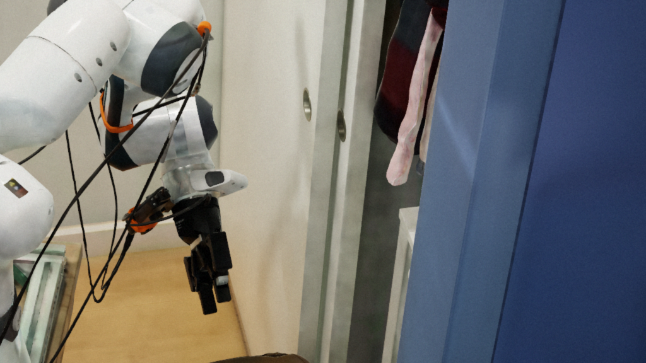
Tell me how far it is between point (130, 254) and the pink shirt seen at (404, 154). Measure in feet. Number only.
4.5
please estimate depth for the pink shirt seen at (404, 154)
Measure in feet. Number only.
7.7
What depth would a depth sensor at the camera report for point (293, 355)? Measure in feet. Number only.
9.2
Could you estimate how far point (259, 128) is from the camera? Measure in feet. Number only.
9.9
